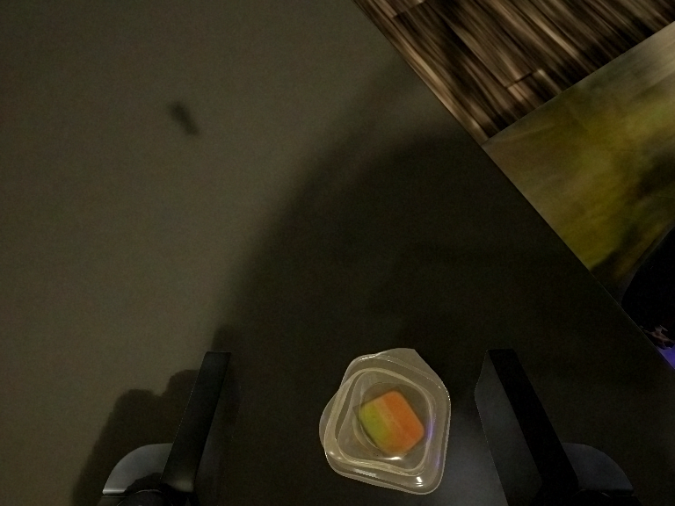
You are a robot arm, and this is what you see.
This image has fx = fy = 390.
Depth reading at the spot at pixel (447, 47)? Answer in millimeters. Say it as you would aloud. one thousand three hundred thirty-four millimetres
Can you tell me whether the spot at pixel (547, 19) or the spot at pixel (148, 417) is closer to the camera? the spot at pixel (148, 417)
Compute the depth of the spot at pixel (420, 184) in camera coordinates. Answer in millimeters. Say it as you would aloud. one hundred seventy-nine millimetres
Which of the spot at pixel (612, 362) and the spot at pixel (204, 50) is at the greater distance from the camera? the spot at pixel (204, 50)
Give the 3D distance separating the spot at pixel (351, 339) and the spot at pixel (148, 417). Answer in millimeters. Say it as you would aloud. eighty-five millimetres
What is the depth value of the spot at pixel (351, 339)? Answer in millimeters. Say it as you would aloud. one hundred sixty millimetres
how far apart the spot at pixel (204, 50) and the spot at pixel (547, 19)
Answer in millimeters. Say it as you would aloud. one thousand five hundred fifty-six millimetres
